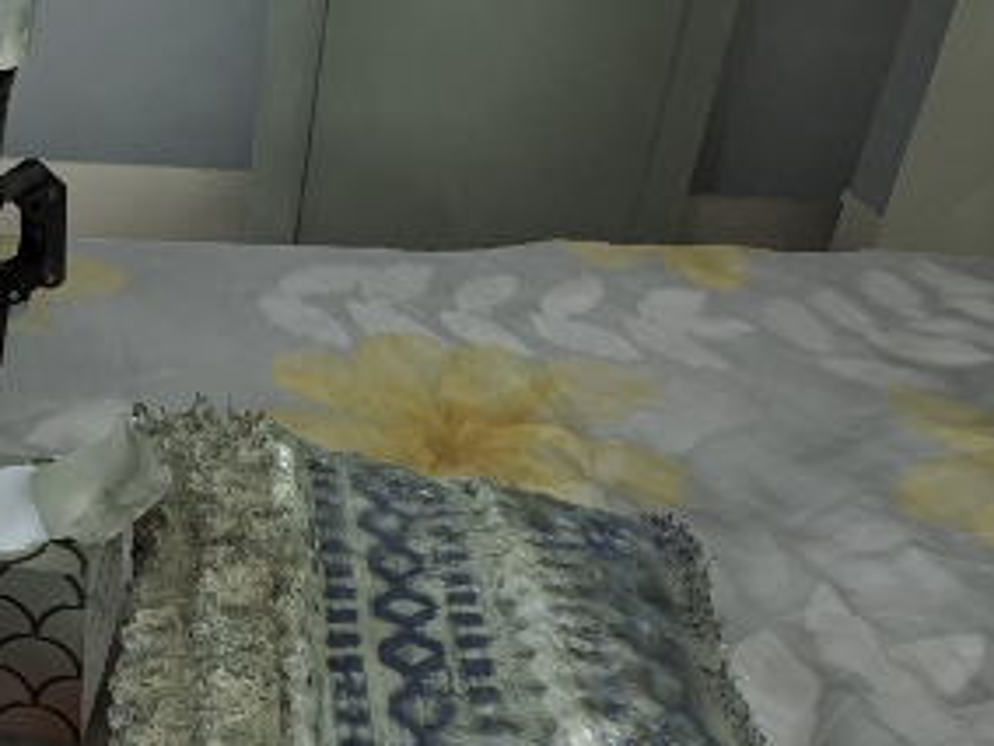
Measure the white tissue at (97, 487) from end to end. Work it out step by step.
True size ≈ 8.1 cm
Edges: (42, 523), (153, 452)
Size in the image = √((153 − 42)² + (523 − 452)²) = 132 px
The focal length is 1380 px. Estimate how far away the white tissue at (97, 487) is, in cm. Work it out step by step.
Distance from the camera = focal length × true size ÷ size in the image = 1380 × 8.1 ÷ 132 = 84.7 cm
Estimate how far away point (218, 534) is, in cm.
84.4
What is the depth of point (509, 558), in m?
0.85
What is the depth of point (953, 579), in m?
1.11
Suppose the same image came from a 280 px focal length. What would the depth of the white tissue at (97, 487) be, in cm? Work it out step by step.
Distance from the camera = focal length × true size ÷ size in the image = 280 × 8.1 ÷ 132 = 17.2 cm
